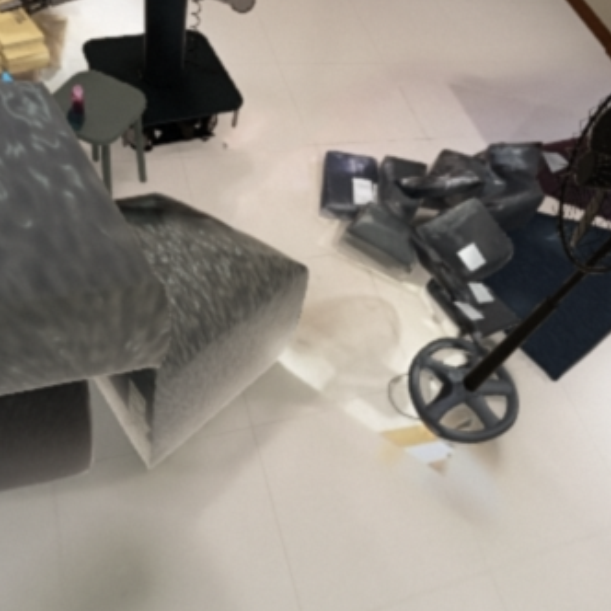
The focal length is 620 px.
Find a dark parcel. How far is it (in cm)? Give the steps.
Location: (374, 234)
Opposite edges: (349, 224), (410, 254)
Apparent span = sqrt((410 - 349)^2 + (254 - 224)^2) = 68 px
Physical span: about 26.3 cm
Depth = focal length * physical span / apparent span = 620 * 26.3 / 68 = 239.8 cm
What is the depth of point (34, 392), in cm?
126.5
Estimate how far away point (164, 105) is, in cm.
240.6
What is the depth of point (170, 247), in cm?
155.3
